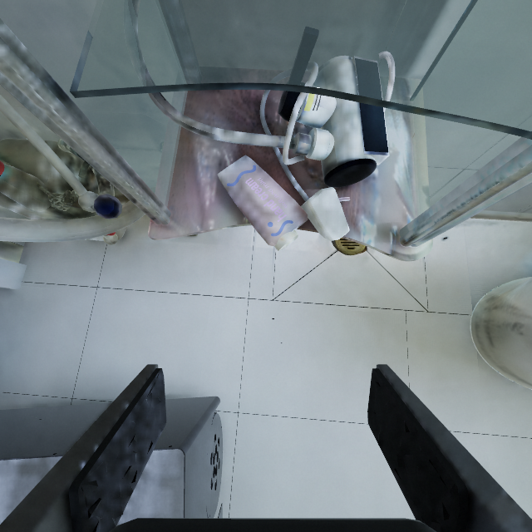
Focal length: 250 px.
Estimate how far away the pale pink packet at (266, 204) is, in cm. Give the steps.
Physical span ≈ 13.4 cm
Opposite edges: (232, 163), (295, 239)
Apparent span = √((295 − 232)² + (239 − 163)²) = 99 px
Depth = focal length × physical span ÷ apparent span = 250 × 13.4 ÷ 99 = 33.8 cm
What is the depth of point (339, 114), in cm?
29.9
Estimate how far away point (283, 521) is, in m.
0.017
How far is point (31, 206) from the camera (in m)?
0.526
